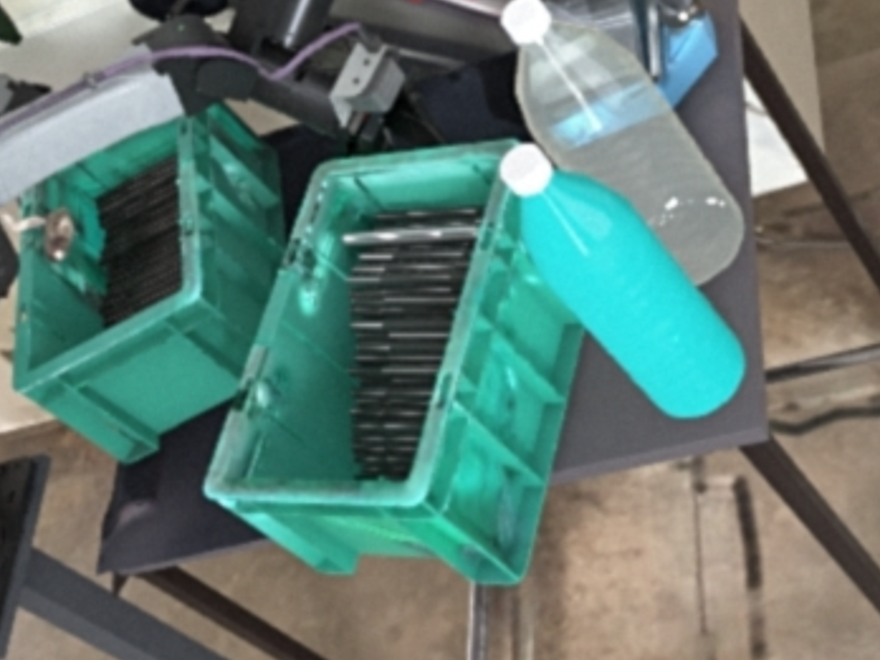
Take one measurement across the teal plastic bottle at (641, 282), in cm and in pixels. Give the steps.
Physical size ≈ 7.7 cm
Edge pixels: (586, 327), (673, 257)
Size in pixels = √((673 - 586)² + (327 - 257)²) = 112 px
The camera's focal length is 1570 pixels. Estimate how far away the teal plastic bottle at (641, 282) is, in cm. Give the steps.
Distance = focal length · physical size / size in pixels = 1570 · 7.7 / 112 = 107.9 cm
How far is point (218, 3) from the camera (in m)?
1.428
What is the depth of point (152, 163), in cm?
161.1
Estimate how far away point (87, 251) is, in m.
1.585
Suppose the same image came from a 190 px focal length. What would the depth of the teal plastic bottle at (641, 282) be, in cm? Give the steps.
Distance = focal length · physical size / size in pixels = 190 · 7.7 / 112 = 13.1 cm
